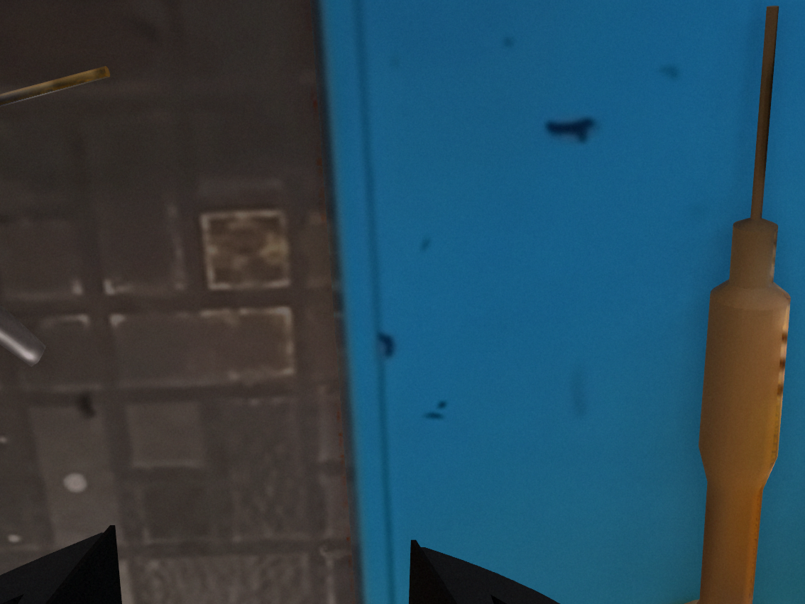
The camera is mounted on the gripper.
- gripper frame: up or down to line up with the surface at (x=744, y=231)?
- up
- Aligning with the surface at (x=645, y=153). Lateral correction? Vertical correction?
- right by 2.4 inches, up by 1.7 inches
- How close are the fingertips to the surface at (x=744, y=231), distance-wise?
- roughly 3.9 inches
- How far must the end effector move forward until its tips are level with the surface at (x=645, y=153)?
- roughly 2.5 inches
